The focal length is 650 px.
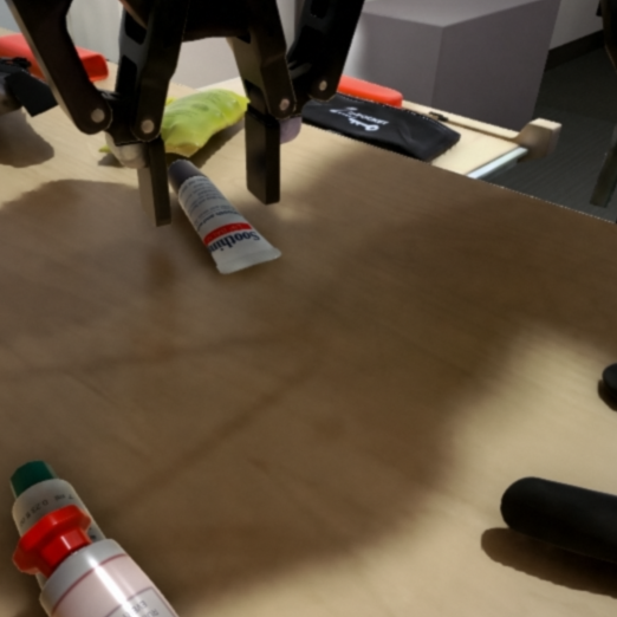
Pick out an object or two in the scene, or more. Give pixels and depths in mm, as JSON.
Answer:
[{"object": "white tube", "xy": [218, 236], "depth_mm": 274}]

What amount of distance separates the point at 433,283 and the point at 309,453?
109mm

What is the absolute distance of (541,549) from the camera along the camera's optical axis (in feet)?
0.527

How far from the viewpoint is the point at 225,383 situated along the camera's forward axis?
209mm

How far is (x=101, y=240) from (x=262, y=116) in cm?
8.9

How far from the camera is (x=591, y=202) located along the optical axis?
2.314ft

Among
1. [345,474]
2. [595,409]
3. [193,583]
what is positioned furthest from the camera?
[595,409]

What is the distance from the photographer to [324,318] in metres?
0.242

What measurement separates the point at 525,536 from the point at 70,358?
0.499ft

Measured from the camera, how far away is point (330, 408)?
20.1 centimetres

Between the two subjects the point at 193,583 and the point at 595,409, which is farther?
the point at 595,409

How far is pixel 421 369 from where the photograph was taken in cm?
21.9

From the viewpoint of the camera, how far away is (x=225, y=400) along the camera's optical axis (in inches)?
7.95

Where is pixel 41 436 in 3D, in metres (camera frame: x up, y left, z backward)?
(-0.038, 0.079, -0.185)

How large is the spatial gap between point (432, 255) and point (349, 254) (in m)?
0.036

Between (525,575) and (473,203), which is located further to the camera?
(473,203)

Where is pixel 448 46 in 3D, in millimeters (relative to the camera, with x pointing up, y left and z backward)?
(759, -407, -1966)

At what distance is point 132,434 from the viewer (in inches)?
7.39
